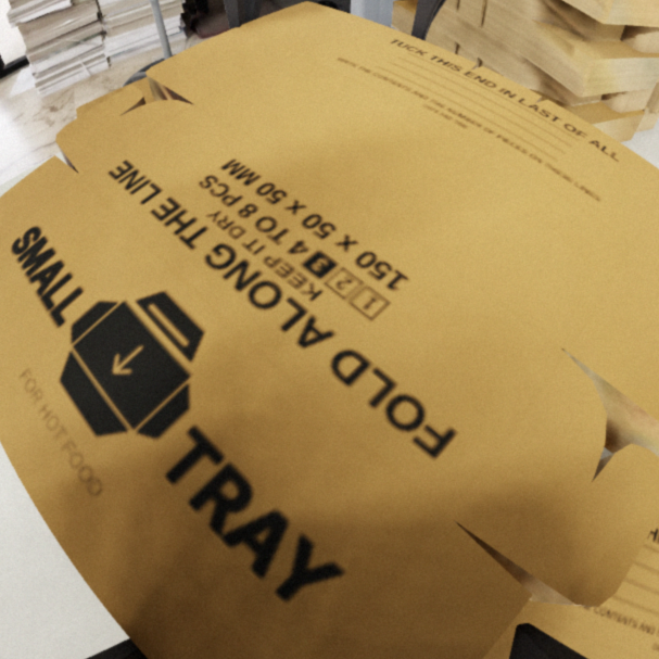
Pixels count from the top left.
Find the depth of pixel 392,71. In centimeters, please. Round it. Around 17 centimeters.
From the camera, how far is pixel 581,405 in centimeters? Round it. Around 10 centimeters.
What's the range from the camera to pixel 540,522 in centimeters? Round it. Around 8 centimeters.
Would pixel 456,289 be farther from the viewpoint than pixel 309,484? Yep.
Pixel 431,33 or pixel 160,240, which one's closer? Pixel 160,240.
Could you work out the distance between pixel 581,405 and pixel 431,33 in centimeters? Round it. Around 40 centimeters.
Give the 3D distance separating pixel 160,240 and pixel 456,289. In centimeters, please. Round it. Around 8 centimeters.
